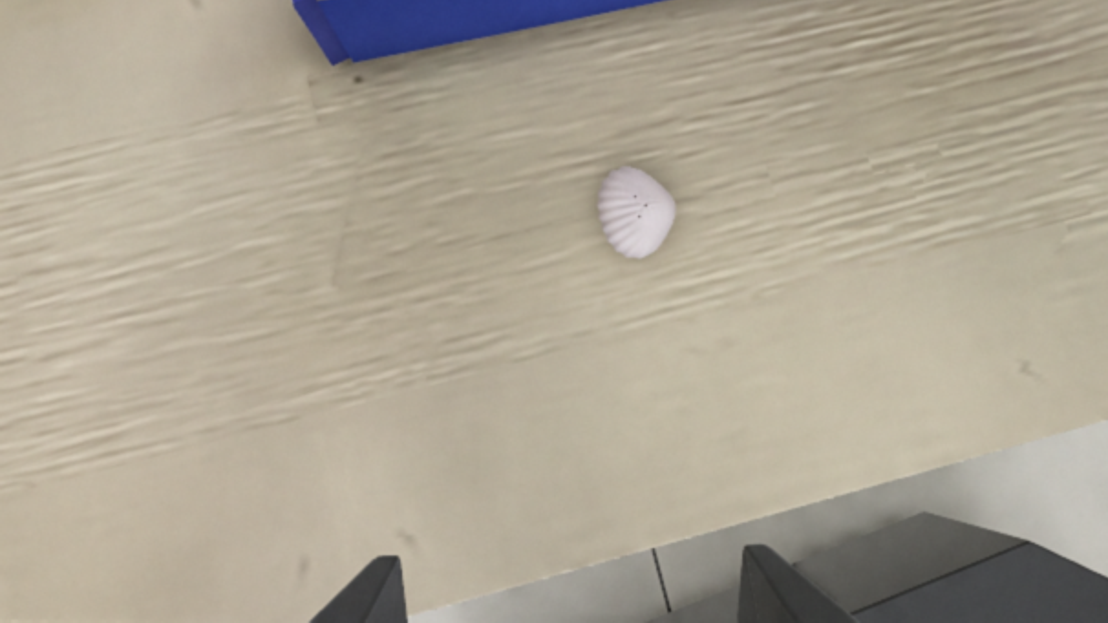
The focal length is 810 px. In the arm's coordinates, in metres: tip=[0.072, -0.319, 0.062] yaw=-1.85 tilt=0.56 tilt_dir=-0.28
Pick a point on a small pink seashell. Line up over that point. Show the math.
Small pink seashell: at (640, 225)
Going straight down, the gripper lands at: (564, 489)
Offset right in the image ≈ 0.024 m
Offset up in the image ≈ 0.076 m
Image right, in the arm's axes = (cos(yaw), sin(yaw)) = (cos(-1.85), sin(-1.85)) = (-0.276, -0.961)
Image up, in the arm's axes = (-sin(yaw), cos(yaw)) = (0.961, -0.276)
Move = offset right * image right + offset up * image up = 0.024 * (-0.276, -0.961) + 0.076 * (0.961, -0.276) = (0.066, -0.044) m
Goal = tip + move = (0.072, -0.319) + (0.066, -0.044) = (0.138, -0.363) m
Length of the move = sqrt(0.066^2 + (-0.044)^2) = 0.079 m
Already lined up (within 0.02 m)? 0.079 >= 0.02, so no
